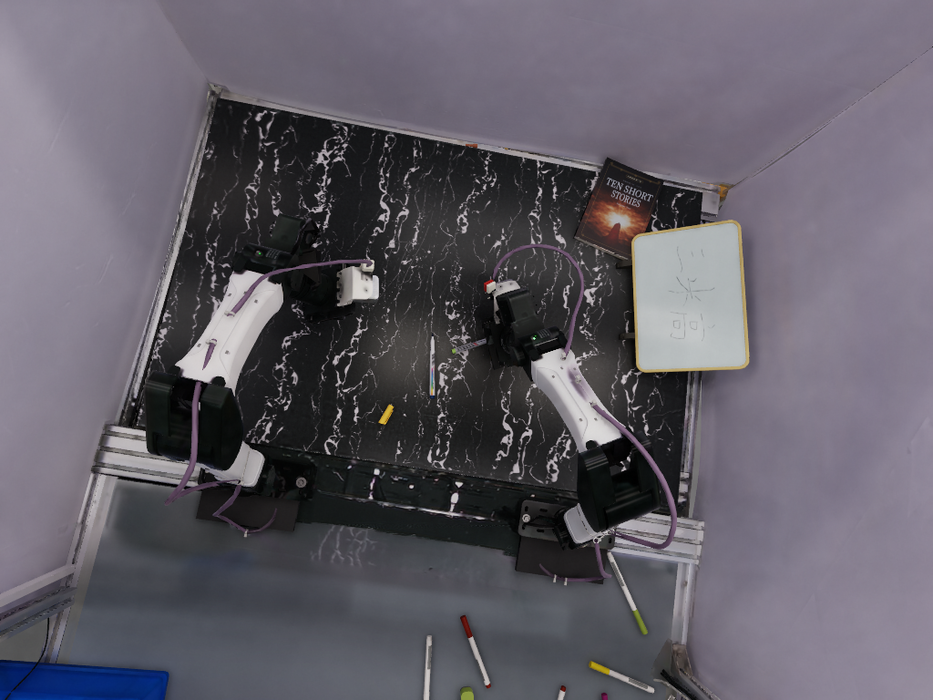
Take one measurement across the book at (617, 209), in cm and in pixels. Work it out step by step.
Physical size ≈ 14.0 cm
Endpoints: (589, 198), (648, 222)
Apparent size = √((648 − 589)² + (222 − 198)²) = 64 px
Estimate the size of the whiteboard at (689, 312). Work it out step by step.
Physical size ≈ 30.1 cm
Endpoints: (684, 227), (693, 370)
Apparent size = √((693 − 684)² + (370 − 227)²) = 143 px
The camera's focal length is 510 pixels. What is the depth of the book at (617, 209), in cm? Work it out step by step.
Depth = focal length × physical size / apparent size = 510 × 14.0 / 64 = 111.6 cm
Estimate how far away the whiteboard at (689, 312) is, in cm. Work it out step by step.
Depth = focal length × physical size / apparent size = 510 × 30.1 / 143 = 107.3 cm
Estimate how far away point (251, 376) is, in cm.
101.8
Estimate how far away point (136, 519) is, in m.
0.960
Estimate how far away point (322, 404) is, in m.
1.027
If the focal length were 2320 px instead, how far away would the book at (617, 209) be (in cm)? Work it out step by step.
Depth = focal length × physical size / apparent size = 2320 × 14.0 / 64 = 507.5 cm
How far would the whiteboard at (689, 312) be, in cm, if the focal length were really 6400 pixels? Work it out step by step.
Depth = focal length × physical size / apparent size = 6400 × 30.1 / 143 = 1347.1 cm
